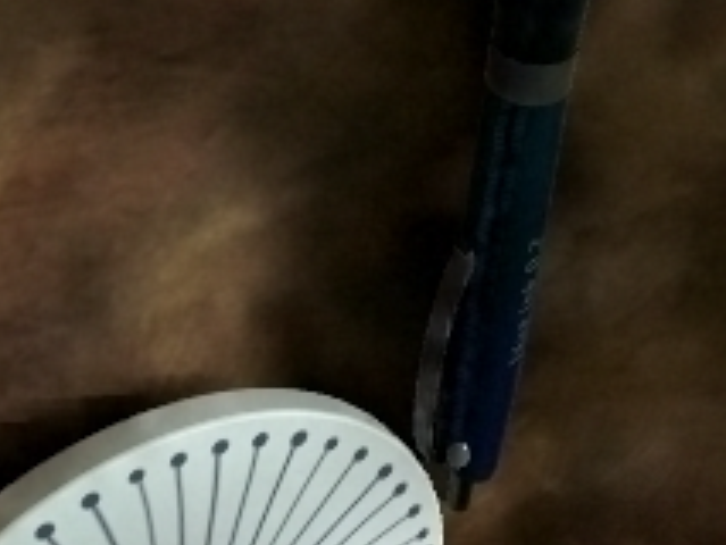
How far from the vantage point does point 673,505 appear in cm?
24.7

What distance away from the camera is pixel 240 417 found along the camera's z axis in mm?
198

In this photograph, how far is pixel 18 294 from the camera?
0.189m

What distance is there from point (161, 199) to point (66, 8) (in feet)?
0.142

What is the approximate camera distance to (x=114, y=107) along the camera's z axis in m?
0.175

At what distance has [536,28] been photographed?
0.554 feet

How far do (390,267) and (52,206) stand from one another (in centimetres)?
5.3

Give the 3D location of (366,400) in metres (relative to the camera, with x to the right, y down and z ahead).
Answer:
(0.001, 0.020, 0.229)

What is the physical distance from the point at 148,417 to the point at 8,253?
0.029 meters

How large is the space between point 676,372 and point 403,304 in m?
0.047

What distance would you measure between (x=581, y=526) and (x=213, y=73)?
12.1 cm

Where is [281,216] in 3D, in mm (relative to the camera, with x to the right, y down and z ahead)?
(-11, -8, 202)

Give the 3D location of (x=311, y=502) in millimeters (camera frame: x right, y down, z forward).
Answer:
(-8, 35, 216)

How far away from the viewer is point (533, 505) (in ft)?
0.841

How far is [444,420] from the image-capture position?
22.3 cm

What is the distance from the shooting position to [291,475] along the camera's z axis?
210 mm

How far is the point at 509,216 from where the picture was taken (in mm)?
189

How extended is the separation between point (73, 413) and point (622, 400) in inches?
3.46
